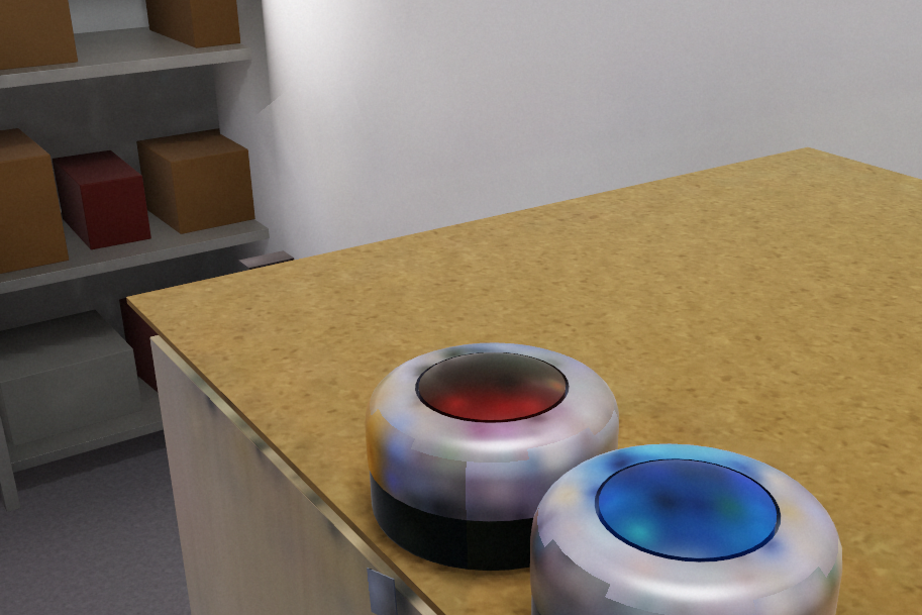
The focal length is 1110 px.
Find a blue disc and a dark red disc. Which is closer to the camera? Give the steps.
Blue disc: at (720, 527), depth ~ 24.4 cm
Dark red disc: at (496, 377), depth ~ 30.9 cm
Comparison: 24.4 < 30.9
Answer: blue disc
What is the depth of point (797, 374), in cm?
40.4
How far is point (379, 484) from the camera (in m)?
0.303
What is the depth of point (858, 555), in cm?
30.3
